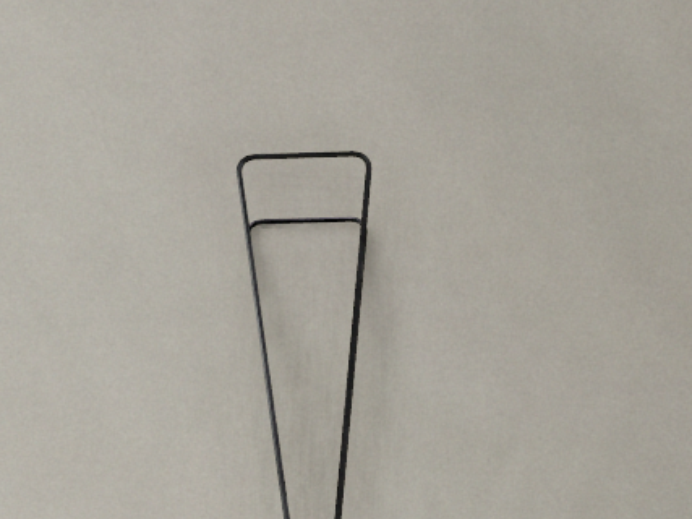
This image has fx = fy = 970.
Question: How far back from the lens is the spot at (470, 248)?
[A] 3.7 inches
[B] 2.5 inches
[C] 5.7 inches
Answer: [C] 5.7 inches

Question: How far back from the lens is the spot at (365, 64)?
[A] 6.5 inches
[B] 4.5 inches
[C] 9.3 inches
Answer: [A] 6.5 inches

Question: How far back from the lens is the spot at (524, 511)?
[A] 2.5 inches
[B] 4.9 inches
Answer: [B] 4.9 inches

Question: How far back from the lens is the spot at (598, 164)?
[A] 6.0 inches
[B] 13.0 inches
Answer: [A] 6.0 inches

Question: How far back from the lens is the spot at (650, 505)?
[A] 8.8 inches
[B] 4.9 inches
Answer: [B] 4.9 inches

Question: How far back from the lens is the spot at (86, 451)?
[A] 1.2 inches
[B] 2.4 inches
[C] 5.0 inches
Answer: [C] 5.0 inches

